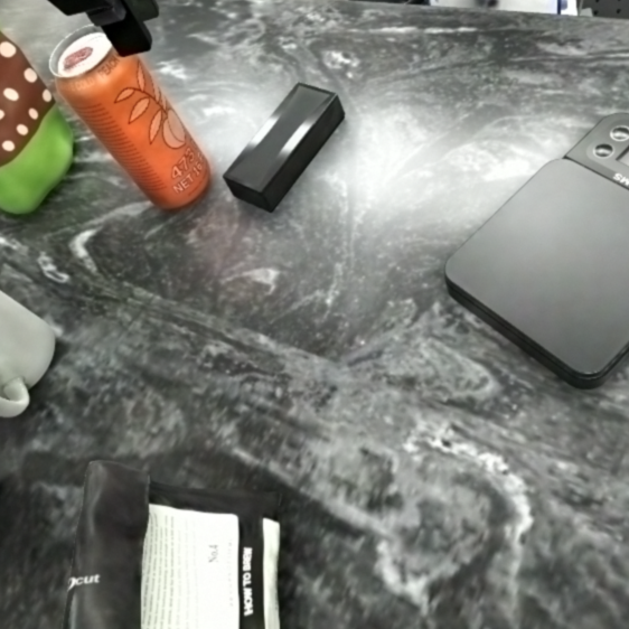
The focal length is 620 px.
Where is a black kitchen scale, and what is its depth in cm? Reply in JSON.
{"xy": [580, 269], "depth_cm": 40.4}
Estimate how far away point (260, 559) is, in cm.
37.5
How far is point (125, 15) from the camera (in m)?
0.361
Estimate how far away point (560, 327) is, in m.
0.390
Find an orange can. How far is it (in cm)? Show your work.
Location: (116, 116)
Edges: (100, 143), (162, 91)
Apparent size = √((162 − 100)² + (143 − 91)²) = 81 px
True size ≈ 6.5 cm
Depth = focal length × true size ÷ apparent size = 620 × 6.5 ÷ 81 = 49.8 cm
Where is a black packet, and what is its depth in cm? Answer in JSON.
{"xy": [189, 559], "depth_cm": 34.7}
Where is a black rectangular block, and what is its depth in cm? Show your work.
Location: (306, 119)
Edges: (242, 200), (326, 90)
Apparent size = √((326 − 242)² + (200 − 90)²) = 138 px
True size ≈ 12.2 cm
Depth = focal length × true size ÷ apparent size = 620 × 12.2 ÷ 138 = 54.8 cm
